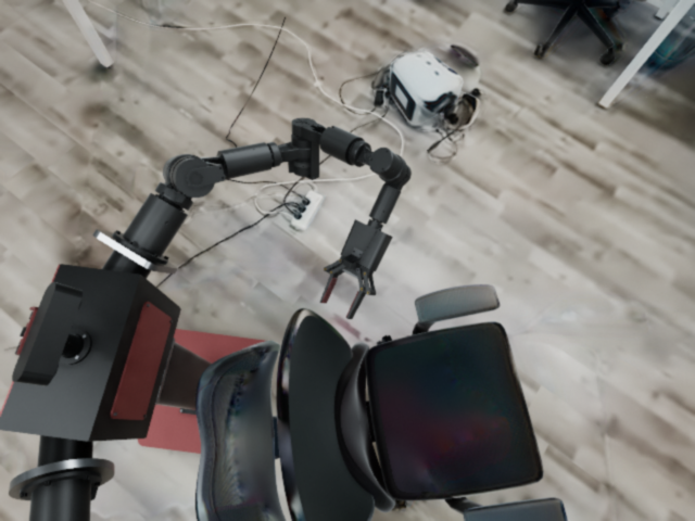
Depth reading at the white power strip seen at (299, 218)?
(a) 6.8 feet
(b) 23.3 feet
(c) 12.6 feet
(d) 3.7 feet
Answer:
a
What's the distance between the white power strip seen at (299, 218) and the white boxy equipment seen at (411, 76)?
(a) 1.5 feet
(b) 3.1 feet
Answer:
b
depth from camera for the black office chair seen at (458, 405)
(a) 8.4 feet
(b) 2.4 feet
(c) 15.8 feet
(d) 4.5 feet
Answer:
d
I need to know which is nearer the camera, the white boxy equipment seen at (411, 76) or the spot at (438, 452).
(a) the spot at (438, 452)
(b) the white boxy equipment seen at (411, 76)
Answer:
a
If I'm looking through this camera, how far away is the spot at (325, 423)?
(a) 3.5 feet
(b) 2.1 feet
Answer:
a
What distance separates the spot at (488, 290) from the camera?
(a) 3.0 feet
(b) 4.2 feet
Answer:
b
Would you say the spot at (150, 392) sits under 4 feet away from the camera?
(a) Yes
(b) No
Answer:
a
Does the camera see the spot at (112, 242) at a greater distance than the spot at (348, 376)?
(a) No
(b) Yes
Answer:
a
